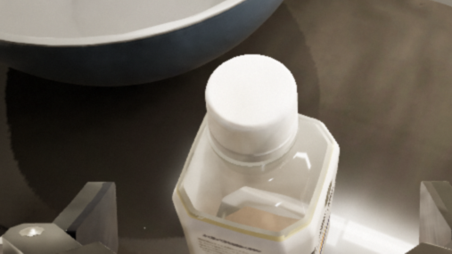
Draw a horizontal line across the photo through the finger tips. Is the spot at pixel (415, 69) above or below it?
The spot at pixel (415, 69) appears above the finger tips in the photo.
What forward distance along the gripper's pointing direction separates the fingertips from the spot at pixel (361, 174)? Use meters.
In the pointing direction, the distance still to close between the jaws and the spot at pixel (361, 174) is 0.230 meters.
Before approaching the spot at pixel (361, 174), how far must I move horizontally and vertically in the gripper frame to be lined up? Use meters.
The in-plane displacement from the gripper axis to the spot at pixel (361, 174) amounts to 0.055 meters right and 0.066 meters down.
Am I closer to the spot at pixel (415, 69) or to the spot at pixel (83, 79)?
Given the spot at pixel (415, 69) and the spot at pixel (83, 79), the closer one to the gripper is the spot at pixel (83, 79).
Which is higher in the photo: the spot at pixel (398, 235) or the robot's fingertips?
In the photo, the robot's fingertips appear higher than the spot at pixel (398, 235).
